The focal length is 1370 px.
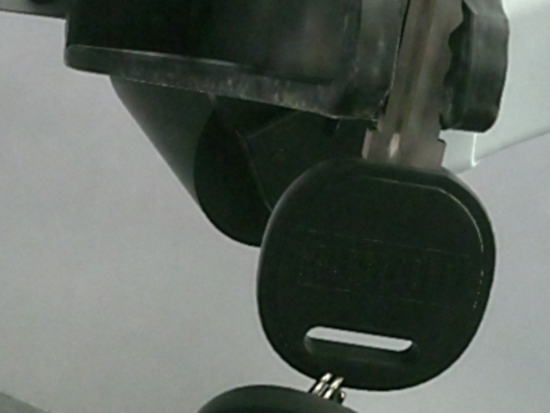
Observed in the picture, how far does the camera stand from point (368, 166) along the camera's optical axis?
153 mm

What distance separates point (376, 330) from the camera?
0.159 m

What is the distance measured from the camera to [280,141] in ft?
1.039

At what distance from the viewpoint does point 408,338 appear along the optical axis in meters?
0.159

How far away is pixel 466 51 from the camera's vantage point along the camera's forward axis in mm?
148

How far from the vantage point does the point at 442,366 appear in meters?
0.161

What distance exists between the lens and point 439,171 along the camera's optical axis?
0.154 meters

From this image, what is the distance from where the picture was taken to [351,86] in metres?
0.147

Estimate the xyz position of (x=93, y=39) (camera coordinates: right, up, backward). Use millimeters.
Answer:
(-28, 26, -213)

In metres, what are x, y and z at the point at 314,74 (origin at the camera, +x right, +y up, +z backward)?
(0.005, 0.016, -0.162)

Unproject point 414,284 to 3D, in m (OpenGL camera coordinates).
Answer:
(0.016, -0.009, -0.157)

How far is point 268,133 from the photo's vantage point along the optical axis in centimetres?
31.4
